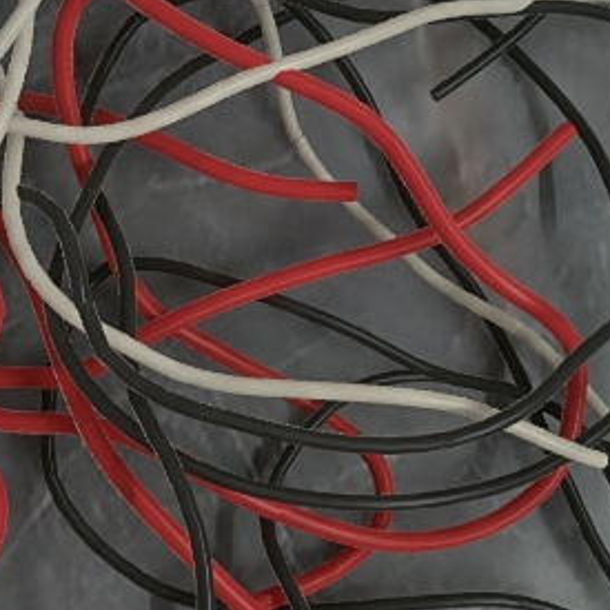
Prompt: how far away is the red cable at (x=313, y=92) from the camera in this shot
I need it in m.
Response: Approximately 0.139 metres.

Prompt: The spot at pixel (x=533, y=127) from the red cable at (x=313, y=92), distance in m?
Response: Approximately 0.047 metres.

Prompt: So how far away from us is the spot at pixel (x=183, y=322) in this picture in m?
Response: Approximately 0.147 metres.

Prompt: what depth is the spot at pixel (x=473, y=287) at
I need it in m.
Response: Approximately 0.165 metres.

